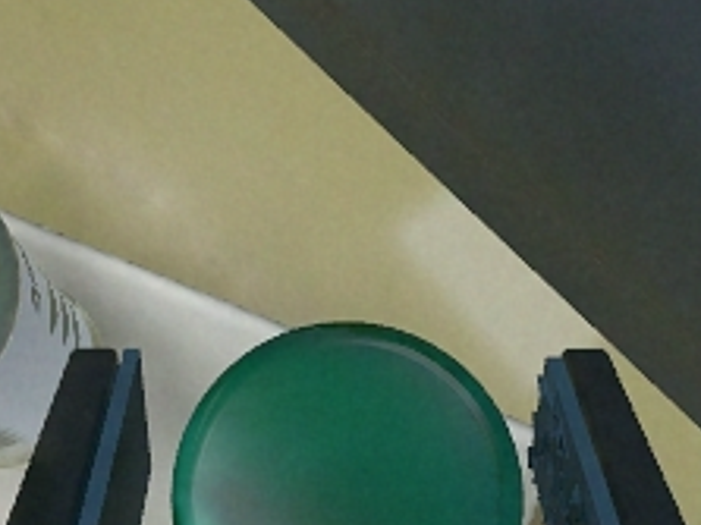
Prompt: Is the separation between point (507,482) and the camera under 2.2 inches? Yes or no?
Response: No

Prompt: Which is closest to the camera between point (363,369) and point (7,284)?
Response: Point (363,369)

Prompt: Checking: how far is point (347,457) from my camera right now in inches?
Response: 4.2 inches

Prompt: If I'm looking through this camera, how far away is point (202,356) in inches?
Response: 8.3 inches

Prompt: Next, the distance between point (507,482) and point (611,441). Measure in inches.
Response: 0.9 inches

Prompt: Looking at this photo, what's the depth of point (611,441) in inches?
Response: 4.9 inches

